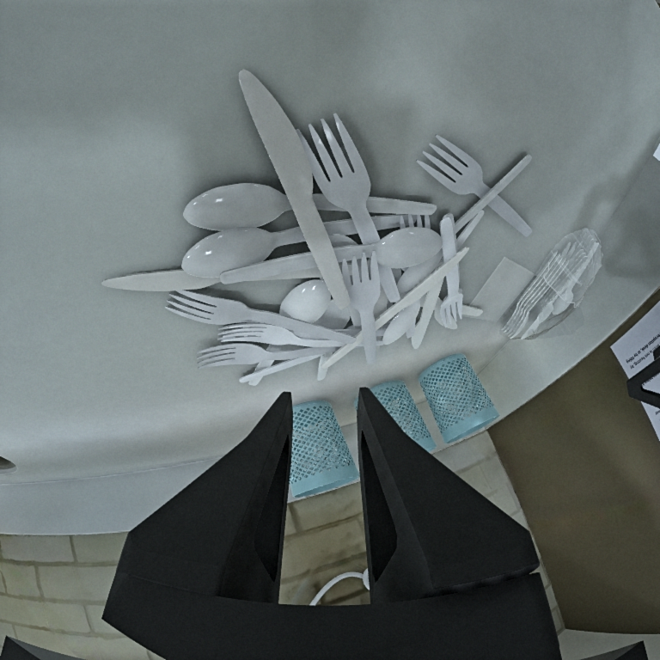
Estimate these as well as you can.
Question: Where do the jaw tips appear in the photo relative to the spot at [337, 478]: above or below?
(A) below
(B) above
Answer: (B) above

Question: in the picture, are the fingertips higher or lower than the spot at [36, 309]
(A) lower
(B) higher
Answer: (A) lower

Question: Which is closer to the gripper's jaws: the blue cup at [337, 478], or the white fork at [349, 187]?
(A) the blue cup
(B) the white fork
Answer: (B) the white fork

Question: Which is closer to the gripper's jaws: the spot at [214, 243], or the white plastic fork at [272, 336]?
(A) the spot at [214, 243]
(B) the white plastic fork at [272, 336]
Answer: (A) the spot at [214, 243]

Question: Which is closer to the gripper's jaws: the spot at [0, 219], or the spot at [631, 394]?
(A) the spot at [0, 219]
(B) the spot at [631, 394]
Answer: (A) the spot at [0, 219]

